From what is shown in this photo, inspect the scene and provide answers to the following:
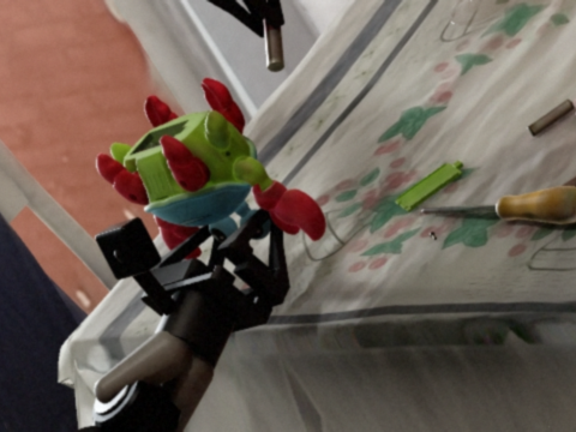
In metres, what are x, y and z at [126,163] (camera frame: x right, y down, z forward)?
(-0.134, -0.043, 2.576)

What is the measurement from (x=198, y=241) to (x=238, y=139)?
0.382 feet

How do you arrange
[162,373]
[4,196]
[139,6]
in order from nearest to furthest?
[162,373] → [4,196] → [139,6]

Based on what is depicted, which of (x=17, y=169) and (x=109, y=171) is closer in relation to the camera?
(x=109, y=171)

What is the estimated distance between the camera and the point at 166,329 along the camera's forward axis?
251.1 centimetres

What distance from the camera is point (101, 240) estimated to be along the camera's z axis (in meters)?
2.51

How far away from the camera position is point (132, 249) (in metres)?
2.49

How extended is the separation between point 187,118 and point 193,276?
13.2 centimetres

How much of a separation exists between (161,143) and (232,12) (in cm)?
14.2

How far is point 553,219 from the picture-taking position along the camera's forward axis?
2.47 metres

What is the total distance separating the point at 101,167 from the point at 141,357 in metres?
0.17

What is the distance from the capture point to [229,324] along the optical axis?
253.1 centimetres

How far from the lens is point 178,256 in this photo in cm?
259.0

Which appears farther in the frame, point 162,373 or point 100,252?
point 100,252

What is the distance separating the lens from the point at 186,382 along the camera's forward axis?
2.51 metres

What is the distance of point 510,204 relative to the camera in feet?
8.25

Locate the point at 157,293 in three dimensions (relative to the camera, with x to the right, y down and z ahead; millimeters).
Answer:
(-105, 63, 2513)

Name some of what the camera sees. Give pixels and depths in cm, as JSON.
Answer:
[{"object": "yellow handled screwdriver", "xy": [552, 198], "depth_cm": 246.7}, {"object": "slim grey battery", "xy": [546, 121], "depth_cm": 262.8}]
